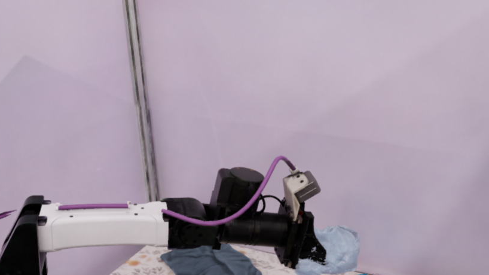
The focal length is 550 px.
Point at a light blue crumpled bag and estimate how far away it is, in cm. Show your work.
Position in the image: (333, 238)
Endpoints: (323, 229), (329, 274)
Apparent size = sqrt((329 - 323)^2 + (274 - 229)^2) = 45 px
Physical size ≈ 7.7 cm
Distance from the camera = focal length * physical size / apparent size = 550 * 7.7 / 45 = 94.1 cm
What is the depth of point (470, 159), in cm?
129.6
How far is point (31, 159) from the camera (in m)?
1.245
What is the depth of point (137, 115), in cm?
157.1
